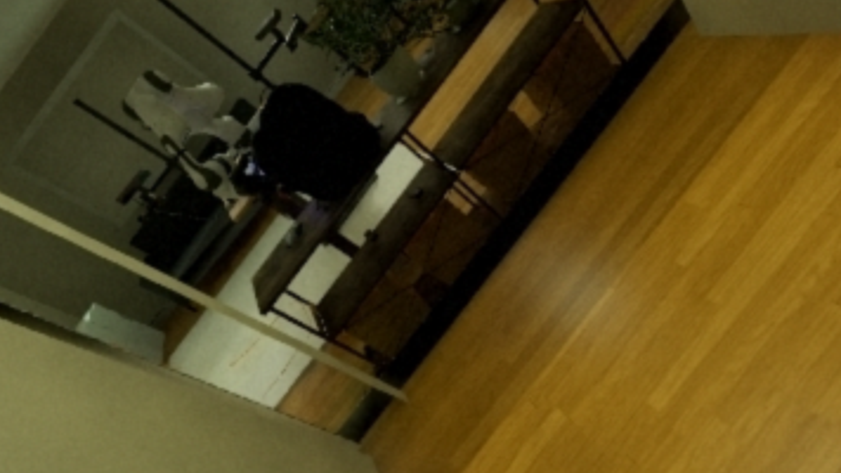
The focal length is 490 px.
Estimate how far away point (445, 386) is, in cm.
211.9
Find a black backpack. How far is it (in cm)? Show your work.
Location: (294, 131)
Edges: (260, 111), (361, 175)
Apparent span = sqrt((361 - 260)^2 + (175 - 111)^2) = 120 px
Actual span: about 40.7 cm
Depth = focal length * actual span / apparent span = 490 * 40.7 / 120 = 166.2 cm
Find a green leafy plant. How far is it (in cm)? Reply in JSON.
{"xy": [398, 79], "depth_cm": 187.0}
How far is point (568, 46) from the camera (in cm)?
209.0
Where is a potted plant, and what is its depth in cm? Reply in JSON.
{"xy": [459, 1], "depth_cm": 184.3}
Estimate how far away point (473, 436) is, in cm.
187.7
